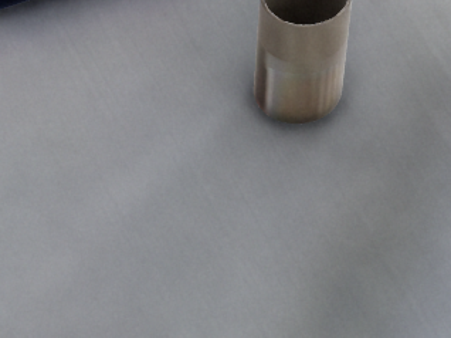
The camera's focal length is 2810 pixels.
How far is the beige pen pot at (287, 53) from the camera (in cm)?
160.6
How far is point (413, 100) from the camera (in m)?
1.639
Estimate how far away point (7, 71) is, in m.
1.655
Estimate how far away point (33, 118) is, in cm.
163.6
